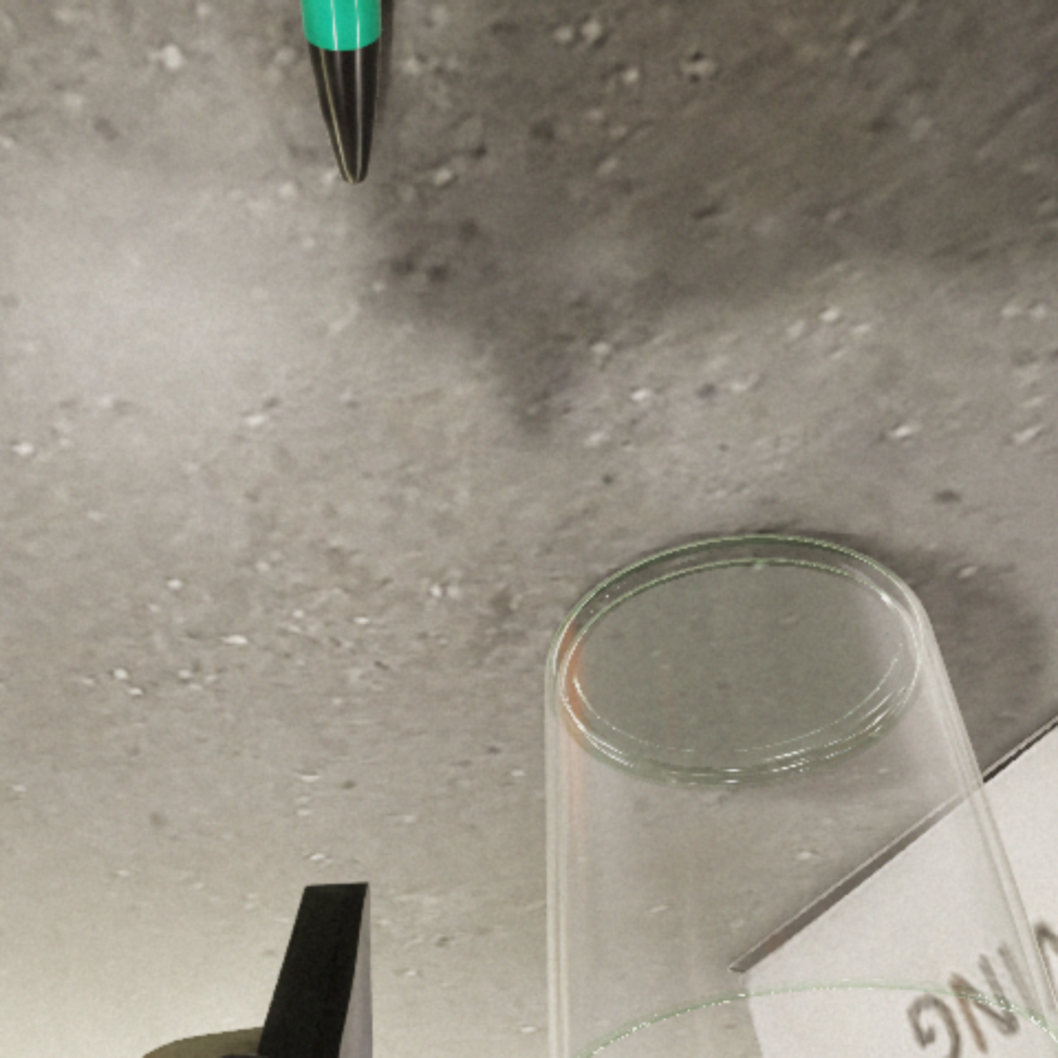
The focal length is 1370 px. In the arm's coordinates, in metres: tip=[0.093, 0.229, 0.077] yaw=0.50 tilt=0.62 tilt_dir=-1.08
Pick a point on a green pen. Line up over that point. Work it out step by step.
Green pen: at (349, 126)
Going straight down, the gripper lands at: (663, 408)
Offset right in the image: about -0.049 m
Offset up in the image: about 0.056 m
Image right, in the arm's axes = (cos(yaw), sin(yaw)) = (cos(0.50), sin(0.50)) = (0.878, 0.479)
Image up, in the arm's axes = (-sin(yaw), cos(yaw)) = (-0.479, 0.878)
Move = offset right * image right + offset up * image up = -0.049 * (0.878, 0.479) + 0.056 * (-0.479, 0.878) = (-0.070, 0.026) m
New position = tip + move = (0.093, 0.229) + (-0.070, 0.026) = (0.023, 0.255) m
Distance to move = sqrt((-0.070)^2 + 0.026^2) = 0.075 m
Lined up to begin with (within 0.02 m)? 0.075 >= 0.02, so no
